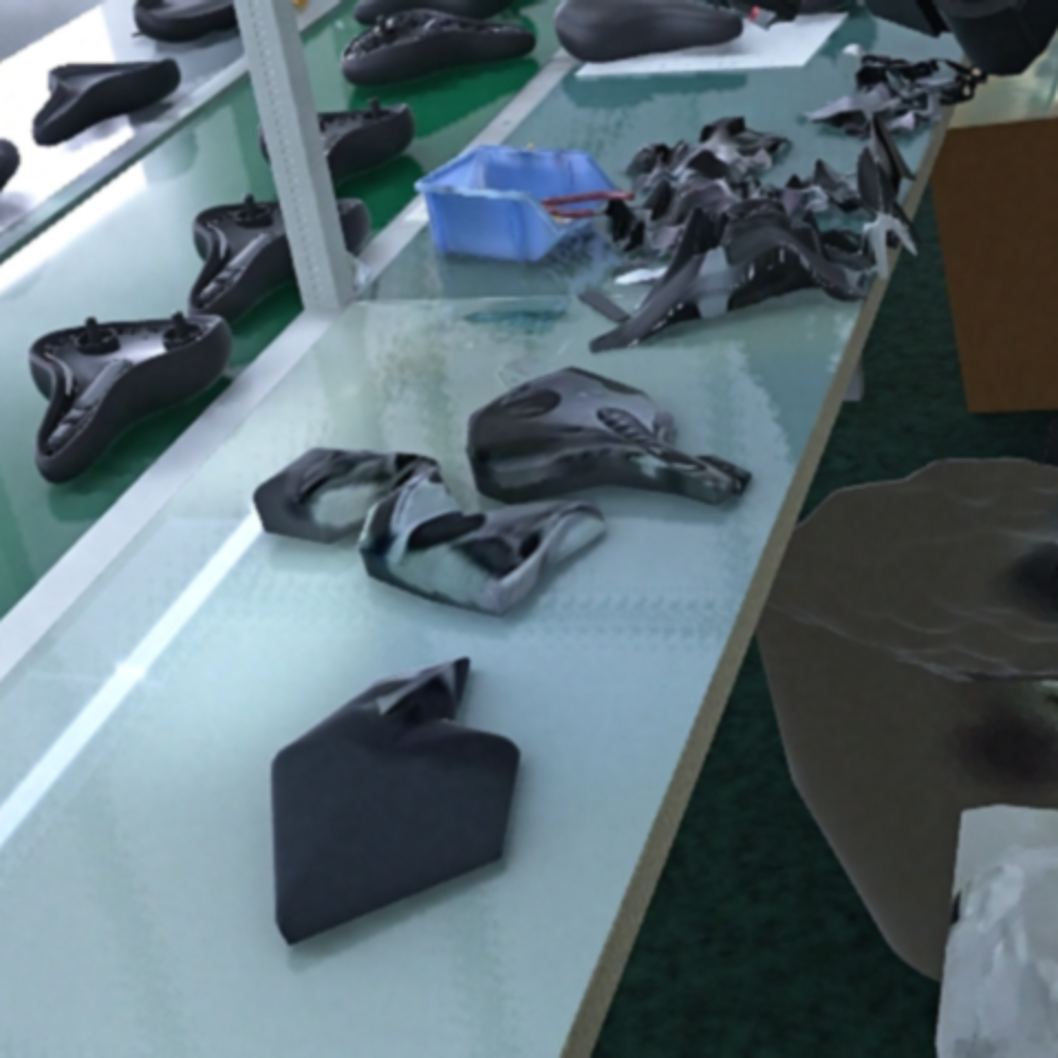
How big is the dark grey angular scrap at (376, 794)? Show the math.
Physical size ≈ 15.7 cm
Edge pixels: (271, 838), (510, 740)
Size in the image = √((510 - 271)² + (838 - 740)²) = 258 px
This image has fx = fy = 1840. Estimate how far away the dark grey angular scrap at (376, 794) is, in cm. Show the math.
Depth = focal length · physical size / size in the image = 1840 · 15.7 / 258 = 112.0 cm
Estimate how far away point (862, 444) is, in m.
2.950
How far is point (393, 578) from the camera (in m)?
1.308
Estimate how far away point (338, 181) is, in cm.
213.5
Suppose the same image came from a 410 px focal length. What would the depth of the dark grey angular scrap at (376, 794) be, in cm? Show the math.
Depth = focal length · physical size / size in the image = 410 · 15.7 / 258 = 24.9 cm
